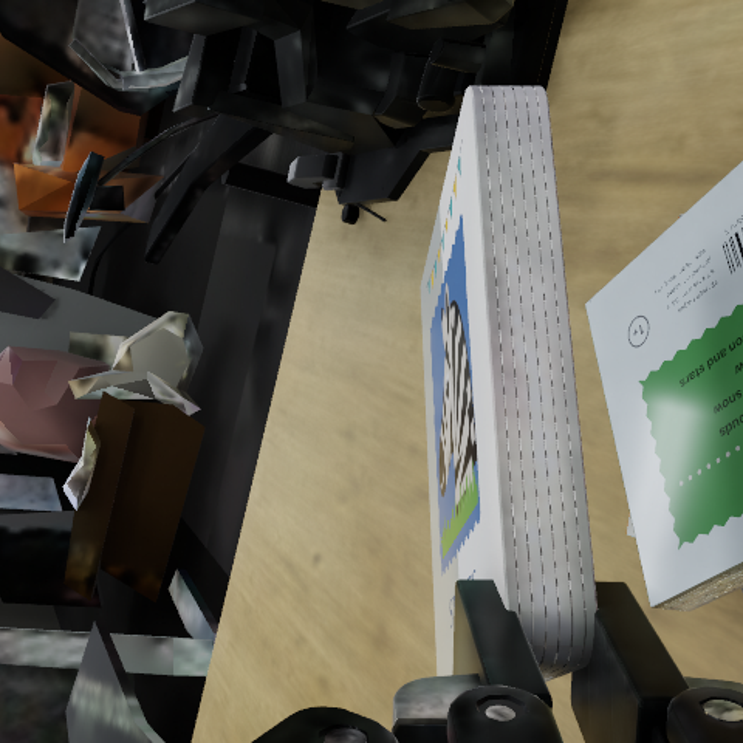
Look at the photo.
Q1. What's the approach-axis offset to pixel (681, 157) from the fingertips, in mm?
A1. 225 millimeters

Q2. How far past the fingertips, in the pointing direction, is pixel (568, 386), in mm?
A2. 7 millimeters

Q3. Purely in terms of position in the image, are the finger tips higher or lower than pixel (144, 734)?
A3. higher

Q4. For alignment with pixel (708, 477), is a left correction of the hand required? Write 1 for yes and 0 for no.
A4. 0

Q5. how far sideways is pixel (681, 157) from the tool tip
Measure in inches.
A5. 3.4 inches right

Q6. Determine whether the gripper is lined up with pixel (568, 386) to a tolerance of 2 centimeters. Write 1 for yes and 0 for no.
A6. 0

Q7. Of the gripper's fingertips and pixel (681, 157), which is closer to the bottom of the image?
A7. the gripper's fingertips

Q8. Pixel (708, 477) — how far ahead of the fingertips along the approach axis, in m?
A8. 0.113 meters

